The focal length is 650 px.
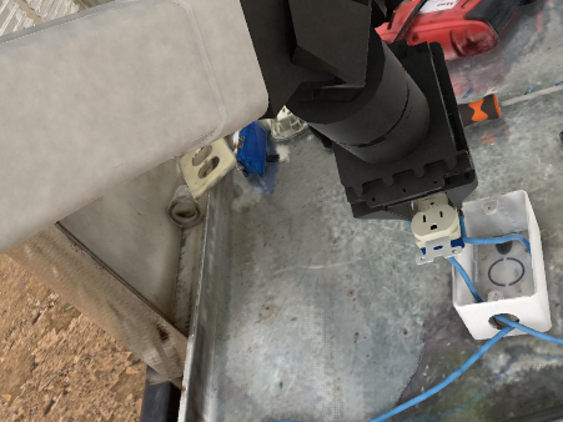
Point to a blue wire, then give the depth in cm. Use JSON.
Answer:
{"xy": [553, 340], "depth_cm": 44.6}

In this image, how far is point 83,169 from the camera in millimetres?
192

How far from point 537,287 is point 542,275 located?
43 mm

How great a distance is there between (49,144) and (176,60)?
53mm

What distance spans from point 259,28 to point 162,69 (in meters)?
0.046

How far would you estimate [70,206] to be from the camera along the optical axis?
19.0 cm

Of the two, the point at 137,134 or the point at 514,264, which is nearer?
the point at 137,134

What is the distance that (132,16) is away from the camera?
203 mm

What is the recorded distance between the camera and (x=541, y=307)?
0.449 m

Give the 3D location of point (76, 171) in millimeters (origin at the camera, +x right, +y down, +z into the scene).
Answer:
(-60, -12, 190)

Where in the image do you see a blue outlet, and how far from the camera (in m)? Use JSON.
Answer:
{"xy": [250, 155], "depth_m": 0.775}

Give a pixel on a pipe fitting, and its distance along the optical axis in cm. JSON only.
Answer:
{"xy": [187, 212], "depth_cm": 81.9}

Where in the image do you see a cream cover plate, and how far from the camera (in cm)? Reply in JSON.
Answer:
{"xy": [192, 179], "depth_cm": 81.4}

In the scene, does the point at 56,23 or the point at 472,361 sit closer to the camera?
the point at 56,23

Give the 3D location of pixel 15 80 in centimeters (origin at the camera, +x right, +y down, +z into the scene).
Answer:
(-7.2, -3.5, 17.5)

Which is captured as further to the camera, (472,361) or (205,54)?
(472,361)

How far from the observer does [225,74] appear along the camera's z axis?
0.225 metres

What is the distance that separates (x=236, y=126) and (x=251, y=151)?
21.62 inches

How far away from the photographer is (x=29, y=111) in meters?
0.179

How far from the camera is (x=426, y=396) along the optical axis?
46.3 centimetres

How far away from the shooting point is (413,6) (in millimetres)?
748
